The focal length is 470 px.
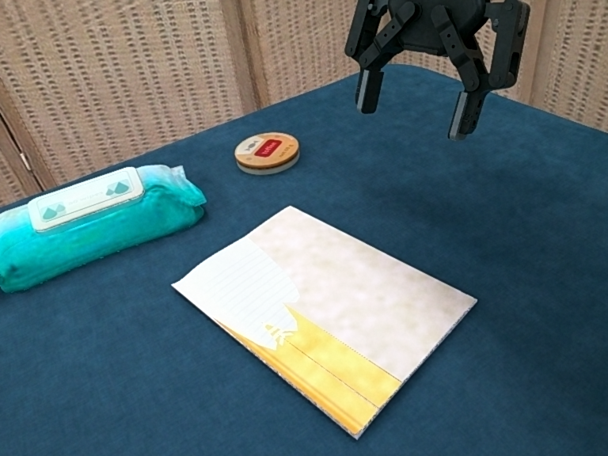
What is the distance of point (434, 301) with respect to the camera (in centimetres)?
37.4

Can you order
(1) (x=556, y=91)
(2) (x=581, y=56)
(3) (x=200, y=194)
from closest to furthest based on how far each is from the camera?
1. (3) (x=200, y=194)
2. (2) (x=581, y=56)
3. (1) (x=556, y=91)

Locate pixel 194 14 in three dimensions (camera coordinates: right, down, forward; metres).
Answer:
(-0.220, -0.429, 0.947)

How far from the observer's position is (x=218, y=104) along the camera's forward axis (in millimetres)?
1070

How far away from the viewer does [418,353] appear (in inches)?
13.28

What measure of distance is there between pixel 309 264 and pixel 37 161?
2.621 feet

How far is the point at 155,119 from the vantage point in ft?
3.373

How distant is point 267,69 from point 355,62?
32.1 cm

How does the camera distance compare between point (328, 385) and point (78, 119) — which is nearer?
point (328, 385)

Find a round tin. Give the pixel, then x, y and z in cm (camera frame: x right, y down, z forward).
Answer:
(267, 146), at (-4.5, -10.1, 58.0)

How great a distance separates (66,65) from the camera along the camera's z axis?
900 millimetres

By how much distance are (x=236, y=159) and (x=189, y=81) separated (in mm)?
528

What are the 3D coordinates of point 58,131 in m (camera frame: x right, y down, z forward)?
(-0.500, -0.196, 0.959)

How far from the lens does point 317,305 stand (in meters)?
0.384

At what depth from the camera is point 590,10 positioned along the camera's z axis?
0.842 metres

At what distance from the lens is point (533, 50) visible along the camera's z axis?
0.957 m

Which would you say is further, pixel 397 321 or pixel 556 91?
pixel 556 91

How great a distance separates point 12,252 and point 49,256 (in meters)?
0.030
